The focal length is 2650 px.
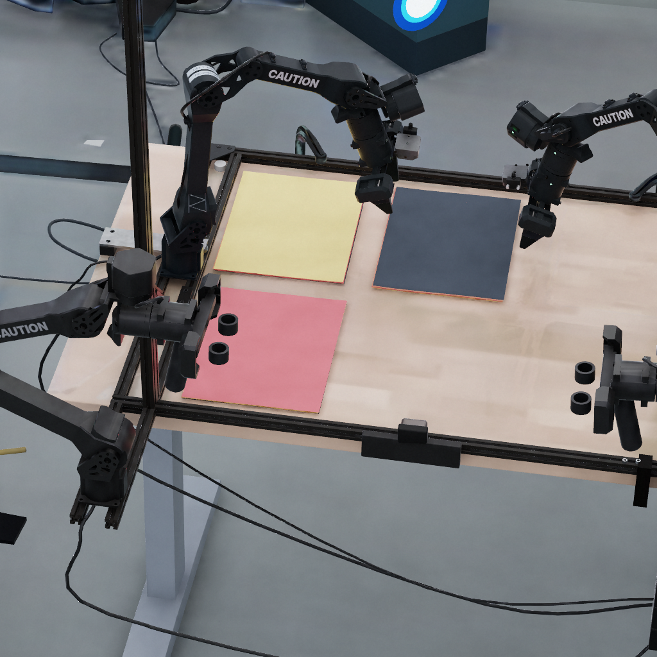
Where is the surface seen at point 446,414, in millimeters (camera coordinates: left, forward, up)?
(-193, 4335, -141)

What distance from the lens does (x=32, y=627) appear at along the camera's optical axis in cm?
506.7

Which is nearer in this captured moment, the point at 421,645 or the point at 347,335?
the point at 347,335

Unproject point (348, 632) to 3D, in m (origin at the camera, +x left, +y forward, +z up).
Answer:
(-0.037, 5.061, -0.581)

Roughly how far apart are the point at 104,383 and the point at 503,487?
1270 millimetres

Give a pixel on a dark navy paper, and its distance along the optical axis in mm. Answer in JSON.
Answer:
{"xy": [471, 247], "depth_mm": 4693}

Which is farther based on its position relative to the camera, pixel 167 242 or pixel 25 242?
pixel 25 242

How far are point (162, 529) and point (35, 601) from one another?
1.116 feet

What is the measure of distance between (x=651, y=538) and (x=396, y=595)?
0.537 metres

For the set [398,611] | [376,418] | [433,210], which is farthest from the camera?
[398,611]

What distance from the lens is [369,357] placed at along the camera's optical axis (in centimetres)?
445.1

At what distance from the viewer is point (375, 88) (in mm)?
4466

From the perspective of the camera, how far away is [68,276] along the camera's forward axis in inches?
234.19

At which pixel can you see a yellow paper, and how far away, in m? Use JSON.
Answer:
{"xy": [303, 208], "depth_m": 4.778}

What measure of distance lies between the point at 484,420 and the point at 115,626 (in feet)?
3.546

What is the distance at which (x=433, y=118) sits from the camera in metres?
6.469

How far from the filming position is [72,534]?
527.4 cm

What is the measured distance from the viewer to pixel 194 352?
3807mm

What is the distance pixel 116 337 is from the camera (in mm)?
3913
